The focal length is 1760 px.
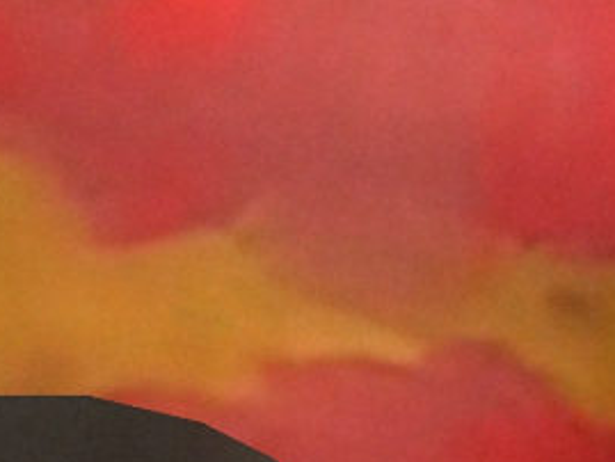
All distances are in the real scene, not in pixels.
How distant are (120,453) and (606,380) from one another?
0.243 feet

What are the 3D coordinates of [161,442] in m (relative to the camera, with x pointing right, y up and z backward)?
(-0.002, -0.003, -0.027)

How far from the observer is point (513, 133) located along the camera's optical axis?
0.323 feet

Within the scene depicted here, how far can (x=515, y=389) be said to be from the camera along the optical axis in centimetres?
9.6

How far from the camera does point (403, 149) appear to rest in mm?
97

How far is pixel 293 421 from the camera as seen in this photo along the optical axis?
93mm

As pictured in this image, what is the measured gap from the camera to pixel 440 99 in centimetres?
9.8

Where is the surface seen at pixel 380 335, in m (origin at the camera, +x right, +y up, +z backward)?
(0.004, -0.006, -0.095)

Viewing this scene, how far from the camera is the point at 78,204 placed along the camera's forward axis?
0.301ft

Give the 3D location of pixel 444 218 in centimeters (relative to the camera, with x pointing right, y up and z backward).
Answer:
(0.7, 0.1, -9.7)

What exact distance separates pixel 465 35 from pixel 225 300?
2.1 cm

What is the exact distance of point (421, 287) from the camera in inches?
3.77

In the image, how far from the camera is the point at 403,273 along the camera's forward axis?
9.6 centimetres

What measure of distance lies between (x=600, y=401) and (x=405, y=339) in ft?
0.038

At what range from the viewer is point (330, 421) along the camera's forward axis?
9.3 centimetres
